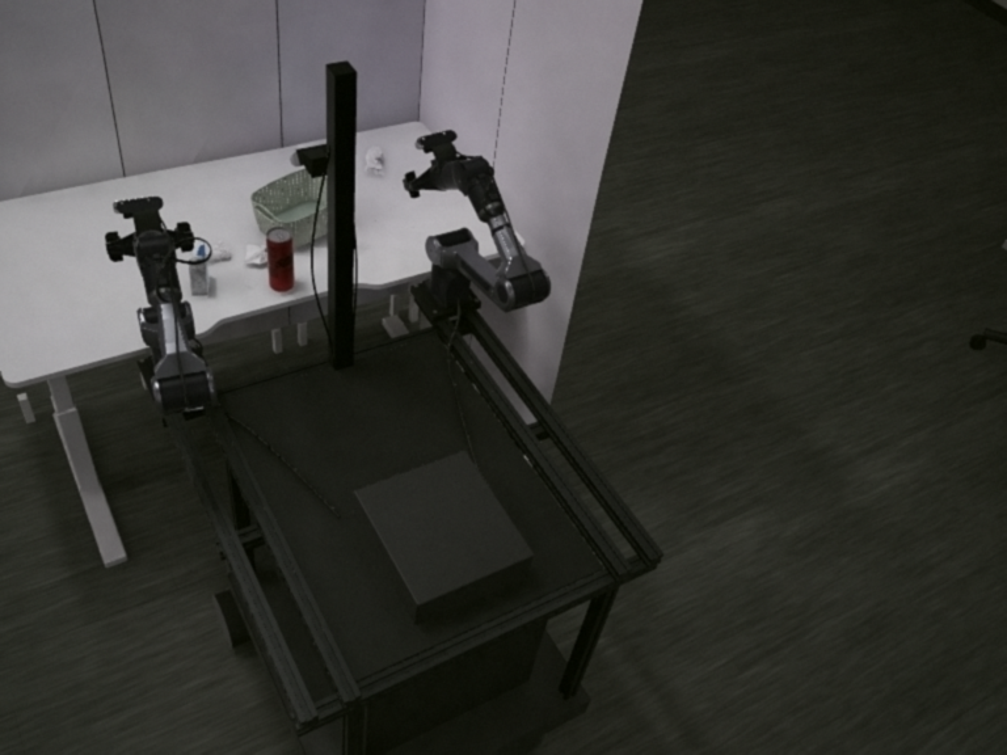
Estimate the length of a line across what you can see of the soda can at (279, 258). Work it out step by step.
Actual size ≈ 14.8 cm
Edge pixels: (279, 226), (281, 292)
Apparent size = √((281 − 279)² + (292 − 226)²) = 66 px
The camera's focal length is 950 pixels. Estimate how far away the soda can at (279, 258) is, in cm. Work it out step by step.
Depth = focal length × actual size ÷ apparent size = 950 × 14.8 ÷ 66 = 213.0 cm
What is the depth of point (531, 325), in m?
2.476
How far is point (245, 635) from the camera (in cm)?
226.8
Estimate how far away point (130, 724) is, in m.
2.172
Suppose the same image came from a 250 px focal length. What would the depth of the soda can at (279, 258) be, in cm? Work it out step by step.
Depth = focal length × actual size ÷ apparent size = 250 × 14.8 ÷ 66 = 56.1 cm
